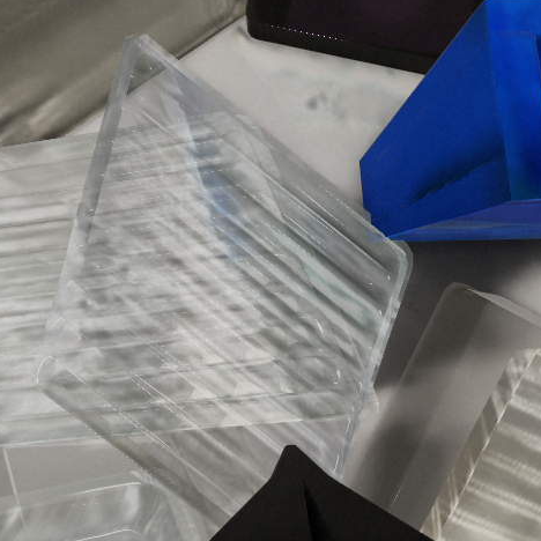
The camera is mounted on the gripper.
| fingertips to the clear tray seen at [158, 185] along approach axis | 1.1 centimetres |
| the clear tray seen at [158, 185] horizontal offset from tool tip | left: 5.8 centimetres |
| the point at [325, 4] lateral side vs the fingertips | right |
